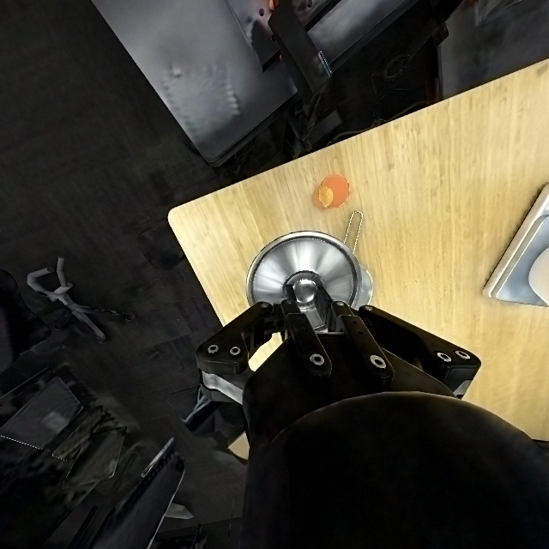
- estimated 3D distance, the spot at pixel (403, 152) to the small orange cup @ (334, 184): 0.121m
- the spot at pixel (539, 308) vs the spot at pixel (187, 128) farther: The spot at pixel (539, 308)
- the small orange cup @ (334, 184) depth value: 0.241m
- the spot at pixel (247, 206) z distance from camera: 0.272m
- estimated depth of the spot at pixel (403, 152): 0.250m
- depth offset the spot at pixel (397, 24) relative to the spot at pixel (365, 11): 0.520m
- distance the spot at pixel (247, 206) to the spot at pixel (539, 308): 0.616m
- camera depth of the spot at pixel (347, 117): 0.831m
